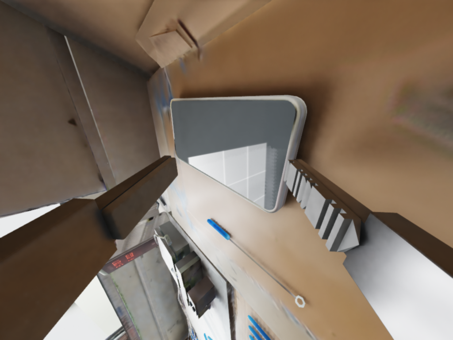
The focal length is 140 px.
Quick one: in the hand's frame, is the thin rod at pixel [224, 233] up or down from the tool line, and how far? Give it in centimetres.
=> Down 11.2 cm
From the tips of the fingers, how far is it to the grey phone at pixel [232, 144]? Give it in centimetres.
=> 4.3 cm
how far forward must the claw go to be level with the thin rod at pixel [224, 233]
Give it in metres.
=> 0.054 m
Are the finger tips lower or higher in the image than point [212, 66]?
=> Lower
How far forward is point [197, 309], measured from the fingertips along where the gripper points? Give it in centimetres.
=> 4.7 cm
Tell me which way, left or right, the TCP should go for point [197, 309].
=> Left
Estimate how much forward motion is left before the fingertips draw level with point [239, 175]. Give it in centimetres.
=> 3.5 cm
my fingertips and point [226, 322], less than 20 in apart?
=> Yes
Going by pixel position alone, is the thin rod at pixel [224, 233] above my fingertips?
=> No
